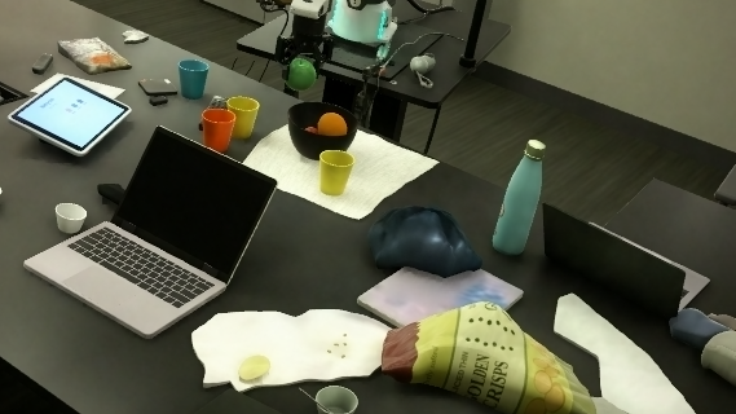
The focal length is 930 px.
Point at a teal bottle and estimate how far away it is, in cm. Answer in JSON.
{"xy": [510, 234], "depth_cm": 194.1}
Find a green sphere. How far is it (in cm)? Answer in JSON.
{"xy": [302, 80], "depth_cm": 216.4}
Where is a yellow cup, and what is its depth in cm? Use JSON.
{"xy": [329, 171], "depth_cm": 204.1}
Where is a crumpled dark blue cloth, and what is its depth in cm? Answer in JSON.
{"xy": [427, 232], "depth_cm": 182.5}
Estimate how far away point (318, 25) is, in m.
2.103
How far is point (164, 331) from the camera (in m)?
1.601
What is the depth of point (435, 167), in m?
2.279
